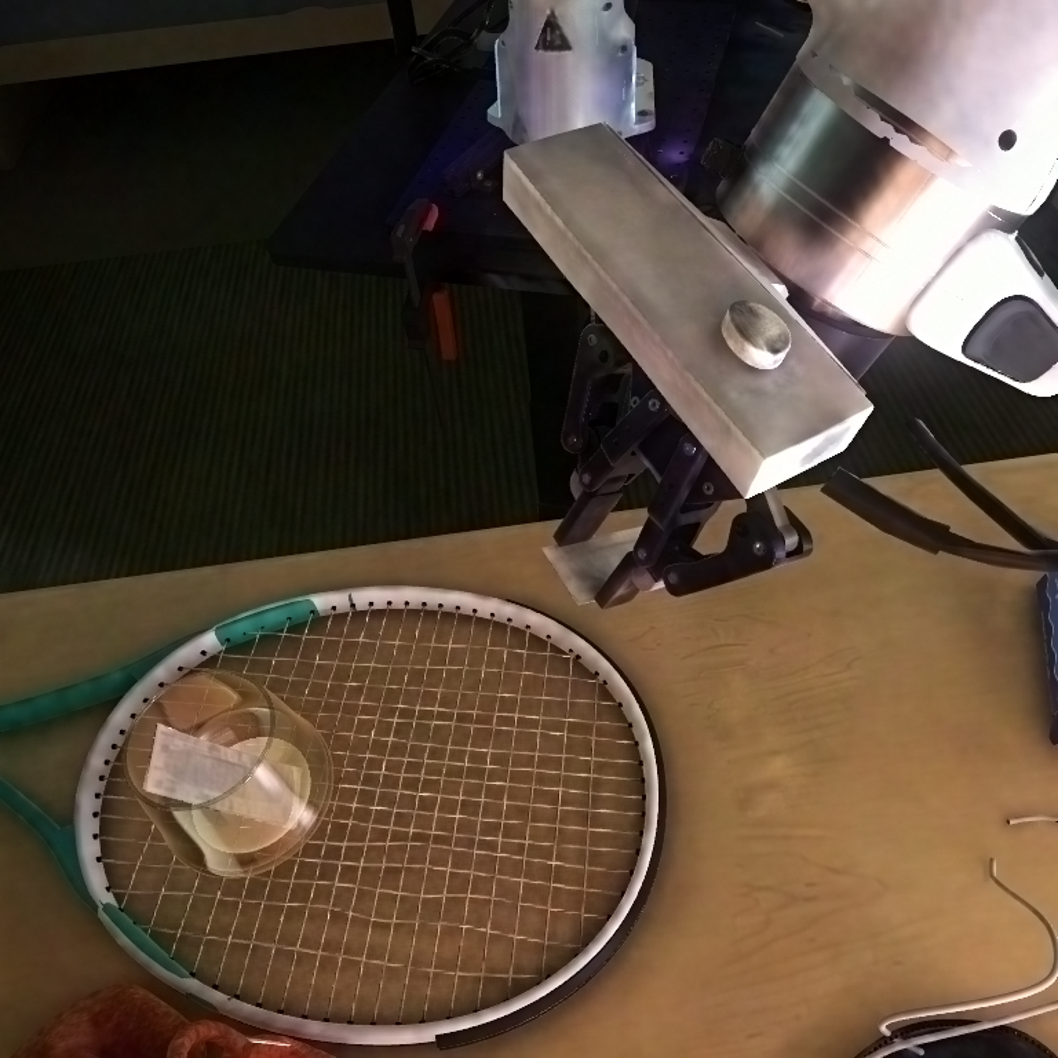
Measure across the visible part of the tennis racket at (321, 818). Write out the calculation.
Real size ≈ 37.6 cm
Edges: (22, 818), (666, 818)
Apparent size = 666 − 22 = 644 px
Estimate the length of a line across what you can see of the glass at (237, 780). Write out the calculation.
Real size ≈ 11.2 cm
Edges: (172, 682), (289, 857)
Apparent size = √((289 − 172)² + (857 − 682)²) = 211 px
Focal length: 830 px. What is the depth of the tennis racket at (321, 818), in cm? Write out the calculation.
Depth = focal length × real size / apparent size = 830 × 37.6 / 644 = 48.5 cm
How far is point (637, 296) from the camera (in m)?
0.227
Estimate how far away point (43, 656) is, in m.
0.589
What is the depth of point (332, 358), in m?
1.969
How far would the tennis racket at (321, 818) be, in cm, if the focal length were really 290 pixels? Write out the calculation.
Depth = focal length × real size / apparent size = 290 × 37.6 / 644 = 16.9 cm
